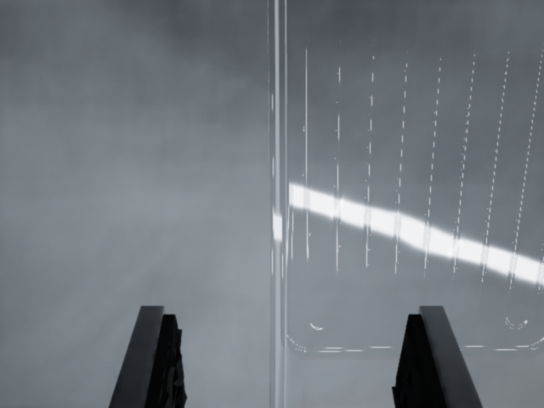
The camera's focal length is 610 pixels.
Input: In this picture, how far from the camera is the spot at (17, 393)?
Output: 22.1 centimetres
Input: Report the depth value at the spot at (32, 34).
Output: 17.5 centimetres
Input: Who's farther from the camera here, the spot at (407, 359) or the spot at (38, 176)?
Output: the spot at (38, 176)
Input: Quick one: depth of the spot at (120, 117)?
Output: 18.4 centimetres
Input: What depth does the camera see the spot at (223, 199) at?
Output: 19.3 centimetres
Input: What's the spatial distance between the spot at (133, 235) and the spot at (17, 393)?
Output: 7.8 centimetres
Input: What's the 3D distance the spot at (38, 176) to the spot at (407, 359)?
Output: 13.2 centimetres
Input: I'd like the distance from the camera to the spot at (133, 235).
Output: 19.8 centimetres
